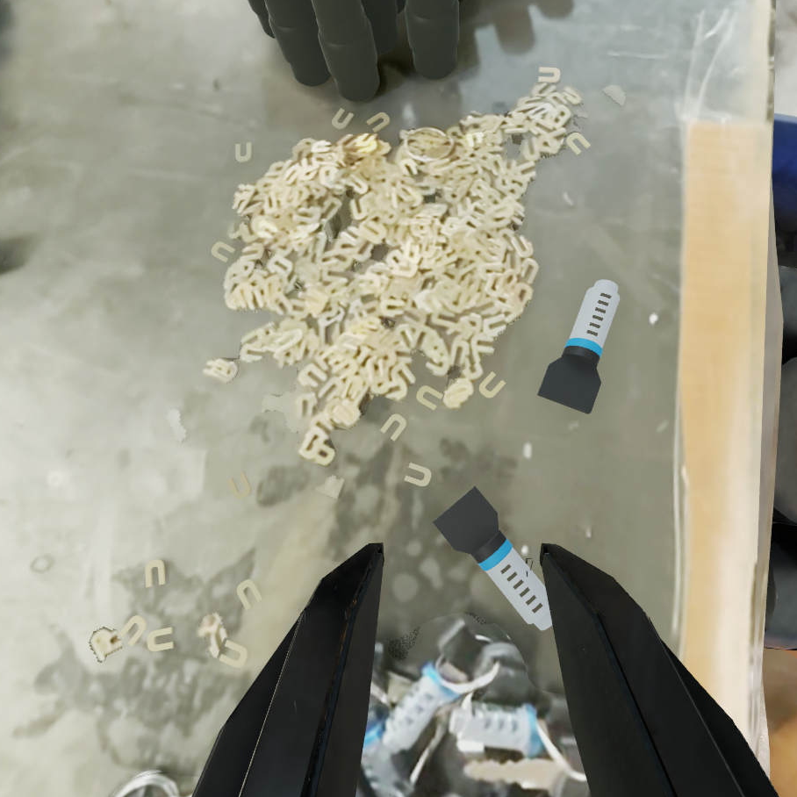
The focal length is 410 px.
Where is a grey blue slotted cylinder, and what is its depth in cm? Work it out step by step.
Location: (569, 383)
Edge pixels: (563, 405), (610, 281)
Span in the image = √((610 − 563)² + (405 − 281)²) = 133 px
Physical span ≈ 5.9 cm
Distance = focal length × physical span / span in the image = 410 × 5.9 / 133 = 18.2 cm
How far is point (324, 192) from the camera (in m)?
0.201
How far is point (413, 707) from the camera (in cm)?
15.2
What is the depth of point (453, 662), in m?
0.159
